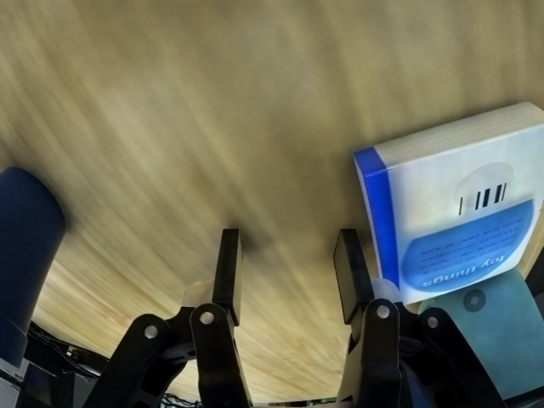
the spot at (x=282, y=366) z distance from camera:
10.1 inches
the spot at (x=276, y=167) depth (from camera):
3.8 inches
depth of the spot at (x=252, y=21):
2.5 inches
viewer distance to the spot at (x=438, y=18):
2.2 inches
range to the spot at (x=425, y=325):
2.8 inches
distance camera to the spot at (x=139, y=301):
6.6 inches
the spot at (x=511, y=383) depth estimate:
2.9 inches
